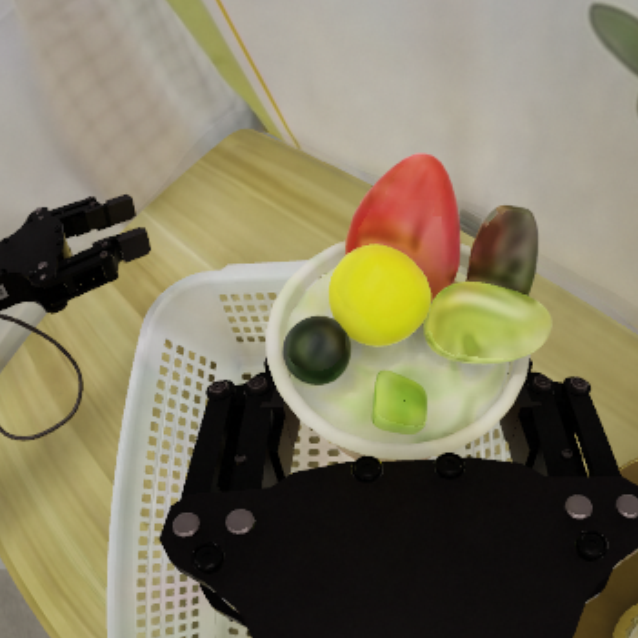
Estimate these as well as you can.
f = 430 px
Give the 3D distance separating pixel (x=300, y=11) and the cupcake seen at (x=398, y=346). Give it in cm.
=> 28.6 cm
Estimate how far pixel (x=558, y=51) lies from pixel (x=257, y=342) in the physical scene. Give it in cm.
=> 29.8 cm
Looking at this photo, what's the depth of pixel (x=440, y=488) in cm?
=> 7.2 cm
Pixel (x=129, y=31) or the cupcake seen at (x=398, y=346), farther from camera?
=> Pixel (x=129, y=31)
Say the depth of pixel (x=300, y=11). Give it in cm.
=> 26.3 cm
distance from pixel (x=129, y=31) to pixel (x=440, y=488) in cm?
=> 49.7 cm
